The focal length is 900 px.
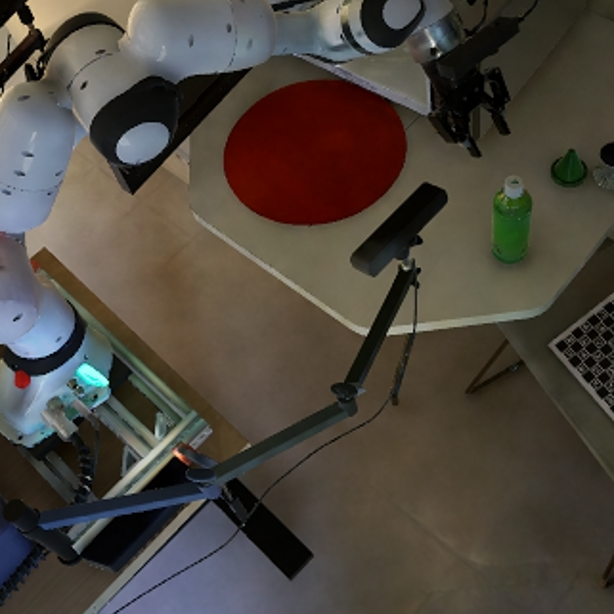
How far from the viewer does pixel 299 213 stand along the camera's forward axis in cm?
171.8

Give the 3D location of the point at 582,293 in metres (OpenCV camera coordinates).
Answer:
(0.568, -0.027, 1.827)

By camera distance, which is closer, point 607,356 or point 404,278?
point 404,278

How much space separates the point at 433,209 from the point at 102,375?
63.7 cm

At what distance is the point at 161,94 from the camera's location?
3.493ft

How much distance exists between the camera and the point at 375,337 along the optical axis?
4.278ft

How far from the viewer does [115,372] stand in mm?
1536

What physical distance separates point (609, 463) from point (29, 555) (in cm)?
100.2

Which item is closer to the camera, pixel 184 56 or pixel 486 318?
pixel 184 56

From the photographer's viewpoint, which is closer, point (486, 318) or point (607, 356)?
point (486, 318)

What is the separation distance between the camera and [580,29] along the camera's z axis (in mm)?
1845

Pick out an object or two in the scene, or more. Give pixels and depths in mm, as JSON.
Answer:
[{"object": "green bottle", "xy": [505, 220], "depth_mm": 1474}, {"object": "red round placemat", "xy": [322, 157], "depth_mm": 1776}]

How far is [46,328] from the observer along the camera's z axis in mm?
1362

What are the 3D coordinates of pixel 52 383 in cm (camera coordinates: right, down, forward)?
(-40.1, 11.9, 145.2)

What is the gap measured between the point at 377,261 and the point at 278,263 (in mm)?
457

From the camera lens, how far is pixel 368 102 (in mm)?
1829

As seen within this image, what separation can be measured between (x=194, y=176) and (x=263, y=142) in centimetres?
15.6

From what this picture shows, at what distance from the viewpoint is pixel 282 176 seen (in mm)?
1767
